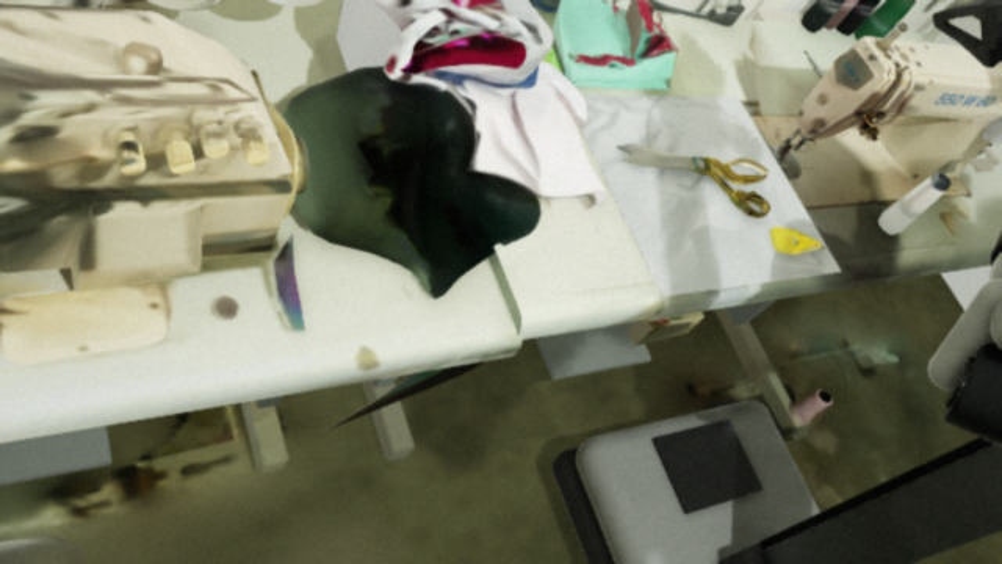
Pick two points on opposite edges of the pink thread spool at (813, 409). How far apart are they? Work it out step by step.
True size ≈ 9.0 cm
Edge pixels: (800, 419), (832, 396)
Size in pixels = √((832 − 800)² + (419 − 396)²) = 39 px
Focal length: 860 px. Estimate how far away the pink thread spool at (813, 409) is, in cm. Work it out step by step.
Distance = focal length × true size ÷ size in pixels = 860 × 9.0 ÷ 39 = 198.5 cm
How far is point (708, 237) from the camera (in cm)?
114.8
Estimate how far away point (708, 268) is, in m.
1.114
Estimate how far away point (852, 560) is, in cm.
130.6
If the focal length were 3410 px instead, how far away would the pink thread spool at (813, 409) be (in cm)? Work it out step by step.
Distance = focal length × true size ÷ size in pixels = 3410 × 9.0 ÷ 39 = 786.9 cm
